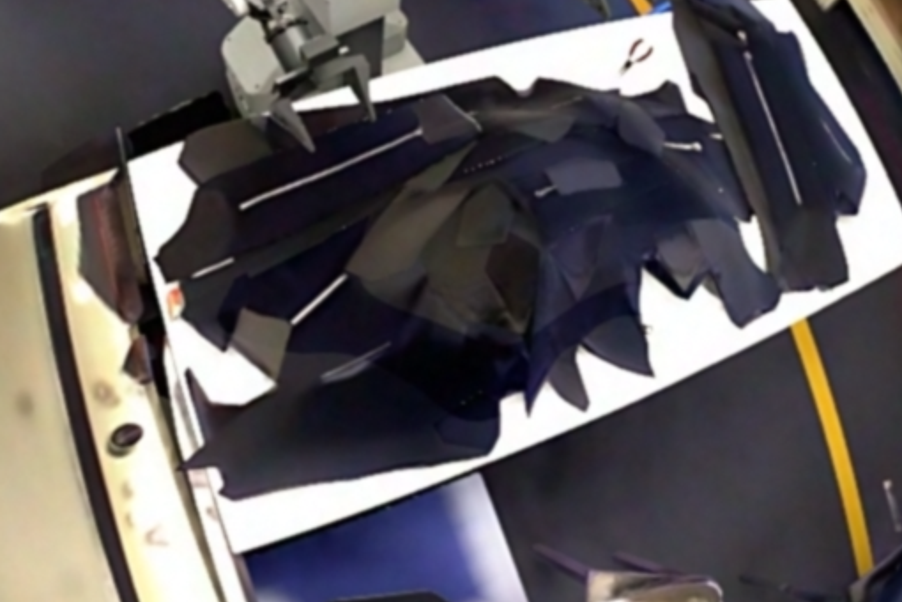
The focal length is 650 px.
how far apart the long black bar @ column 43, row 222 and the dark garment @ column 381, row 151
Answer: 59.4 cm
Figure out the length of the dark garment @ column 381, row 151.
Answer: 49.9 cm
please estimate depth for the long black bar @ column 43, row 222
Answer: 101.9 cm
